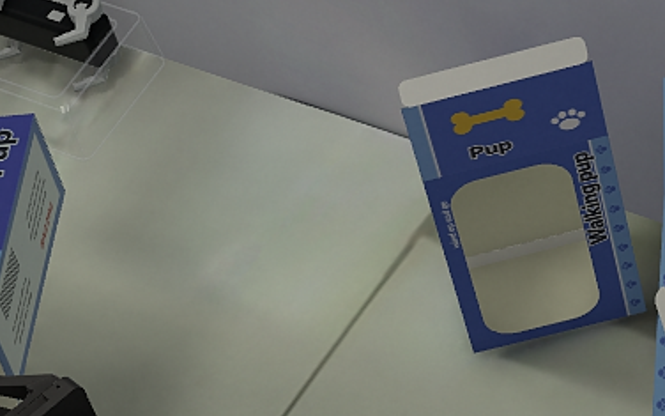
the blue box at x=508, y=190 z distance from camera: 1.86 m.
the robot dog tray at x=115, y=45 depth value: 2.05 m.
the blue box at x=508, y=190 to the robot dog tray at x=115, y=45 dist: 0.35 m.
the spot at pixel x=588, y=135 depth estimate: 1.73 m.
lens-to-spot at pixel x=550, y=236 distance: 1.90 m.
the spot at pixel x=428, y=124 depth estimate: 1.70 m.
depth to the spot at pixel x=6, y=250: 1.70 m.
